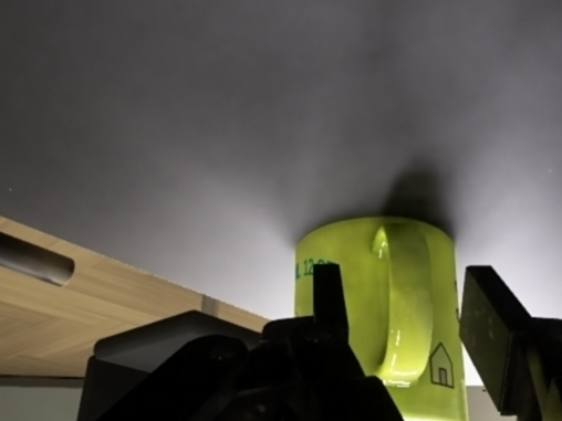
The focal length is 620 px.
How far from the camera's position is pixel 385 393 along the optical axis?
0.094 meters

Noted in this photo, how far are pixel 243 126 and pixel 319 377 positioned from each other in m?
0.151

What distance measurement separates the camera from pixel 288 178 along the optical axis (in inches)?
10.87

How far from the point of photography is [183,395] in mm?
103

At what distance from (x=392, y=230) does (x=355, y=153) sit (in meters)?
0.036

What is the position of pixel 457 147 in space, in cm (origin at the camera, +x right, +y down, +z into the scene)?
(7.1, -2.5, 25.0)

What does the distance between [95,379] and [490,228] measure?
5.193 ft

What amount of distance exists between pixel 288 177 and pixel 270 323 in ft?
0.469

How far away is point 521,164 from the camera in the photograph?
25.8cm

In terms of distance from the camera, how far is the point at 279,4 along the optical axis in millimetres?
190

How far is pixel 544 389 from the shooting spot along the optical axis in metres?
0.105

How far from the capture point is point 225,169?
0.272 m

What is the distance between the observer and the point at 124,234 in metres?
0.333

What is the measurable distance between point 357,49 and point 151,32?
67 millimetres

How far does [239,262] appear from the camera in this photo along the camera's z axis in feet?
1.175

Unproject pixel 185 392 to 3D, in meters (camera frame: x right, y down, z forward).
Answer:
(-0.016, 0.031, 0.104)

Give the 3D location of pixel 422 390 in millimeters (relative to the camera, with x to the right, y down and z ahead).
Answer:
(60, 77, 261)
